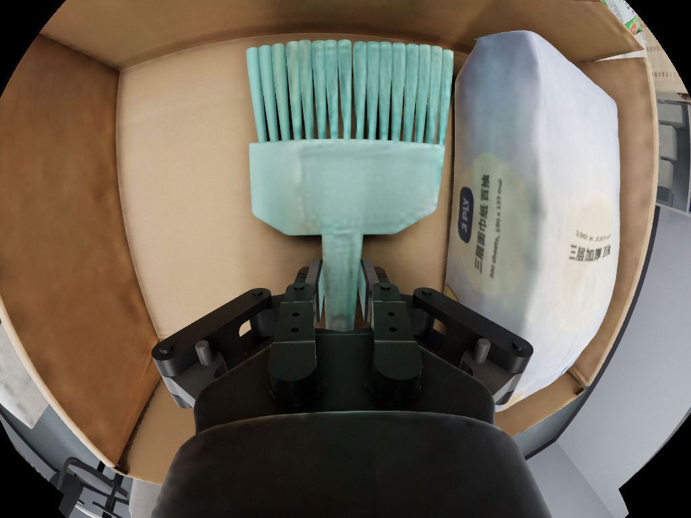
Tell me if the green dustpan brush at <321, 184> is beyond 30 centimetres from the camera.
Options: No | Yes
No
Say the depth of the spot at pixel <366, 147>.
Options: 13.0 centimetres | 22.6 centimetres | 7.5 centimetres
13.0 centimetres
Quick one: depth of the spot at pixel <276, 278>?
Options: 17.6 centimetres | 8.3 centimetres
17.6 centimetres
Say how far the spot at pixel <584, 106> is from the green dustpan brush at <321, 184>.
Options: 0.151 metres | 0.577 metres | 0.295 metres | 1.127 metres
0.151 metres
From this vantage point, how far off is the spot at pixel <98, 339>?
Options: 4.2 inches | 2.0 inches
4.2 inches
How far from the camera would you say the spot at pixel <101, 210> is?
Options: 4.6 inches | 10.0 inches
4.6 inches
